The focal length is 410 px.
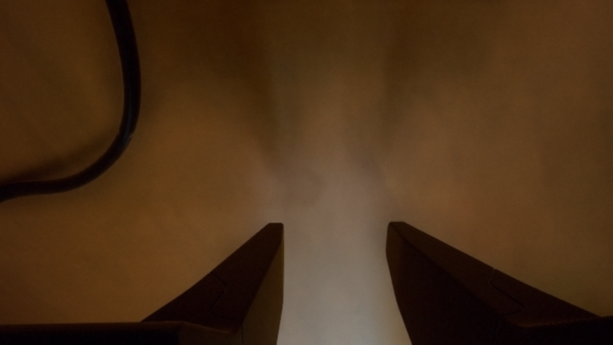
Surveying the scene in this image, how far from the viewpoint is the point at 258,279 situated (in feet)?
0.240

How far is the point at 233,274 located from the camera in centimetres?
7.5

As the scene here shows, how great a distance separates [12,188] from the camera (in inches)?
4.58

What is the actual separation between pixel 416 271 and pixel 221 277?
42 millimetres

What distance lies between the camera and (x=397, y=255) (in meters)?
0.099

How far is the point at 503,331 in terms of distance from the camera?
5.9 centimetres

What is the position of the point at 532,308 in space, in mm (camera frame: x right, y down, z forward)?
(35, 21, 62)

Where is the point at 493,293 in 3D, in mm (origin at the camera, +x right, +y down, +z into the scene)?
(31, 20, 67)

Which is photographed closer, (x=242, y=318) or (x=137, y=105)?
(x=242, y=318)

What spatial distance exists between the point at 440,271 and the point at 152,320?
0.169 ft

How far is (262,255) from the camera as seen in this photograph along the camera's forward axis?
0.084 metres

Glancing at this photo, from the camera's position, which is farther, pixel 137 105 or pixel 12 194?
pixel 12 194

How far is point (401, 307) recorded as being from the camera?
0.321 ft

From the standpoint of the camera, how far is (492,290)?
0.068 m

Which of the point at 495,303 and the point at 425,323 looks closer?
the point at 495,303

